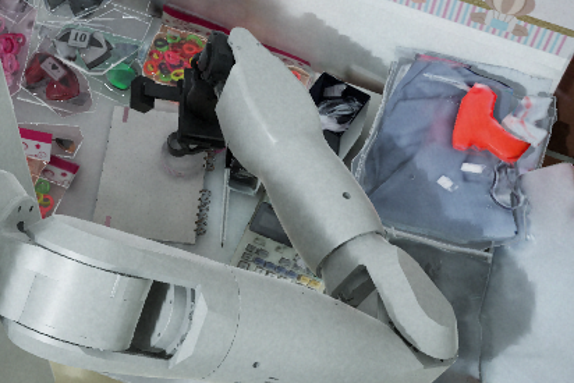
<question>Work out how far the red-orange tagging gun is from the camera's viewpoint.</question>
<answer>Approx. 1.64 m</answer>
<question>In the real world, how long is the bagged grey bow at (95,52)?</question>
<answer>Approx. 0.15 m</answer>
